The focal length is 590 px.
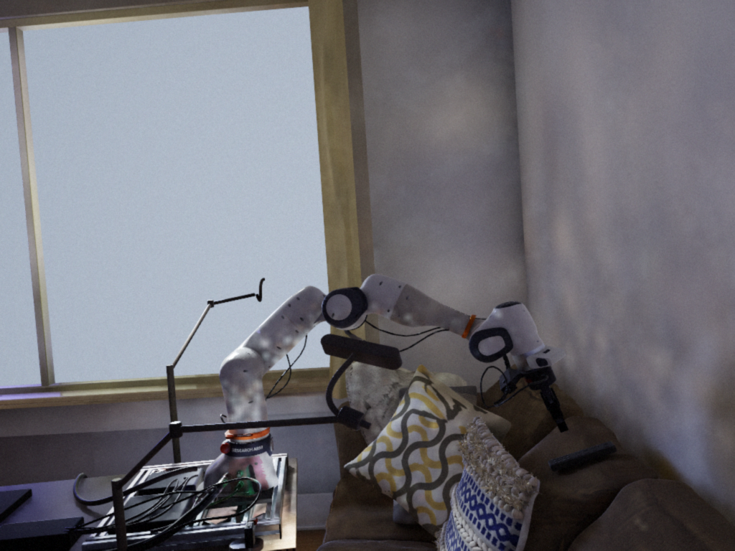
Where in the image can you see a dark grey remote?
(579,454)

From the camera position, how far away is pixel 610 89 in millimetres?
1782

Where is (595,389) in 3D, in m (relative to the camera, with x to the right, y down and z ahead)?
(0.806, 0.405, 2.071)

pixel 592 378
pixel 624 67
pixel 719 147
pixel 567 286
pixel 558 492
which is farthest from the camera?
pixel 567 286

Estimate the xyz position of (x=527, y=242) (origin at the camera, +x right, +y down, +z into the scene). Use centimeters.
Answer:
(77.4, -15.8, 283.8)

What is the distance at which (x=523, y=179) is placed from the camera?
9.270ft

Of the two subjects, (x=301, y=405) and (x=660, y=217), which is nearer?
(x=660, y=217)

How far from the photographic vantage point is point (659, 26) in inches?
57.78

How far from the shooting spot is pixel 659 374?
5.227 ft

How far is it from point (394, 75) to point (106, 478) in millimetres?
2150

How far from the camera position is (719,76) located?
48.79 inches

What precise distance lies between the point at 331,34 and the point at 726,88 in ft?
5.95

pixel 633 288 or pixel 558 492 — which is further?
pixel 633 288

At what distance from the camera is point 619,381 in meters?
1.86

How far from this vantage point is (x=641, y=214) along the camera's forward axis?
1635mm

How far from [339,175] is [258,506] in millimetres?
1525

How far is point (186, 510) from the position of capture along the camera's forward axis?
1.49 m

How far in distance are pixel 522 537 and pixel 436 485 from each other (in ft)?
1.70
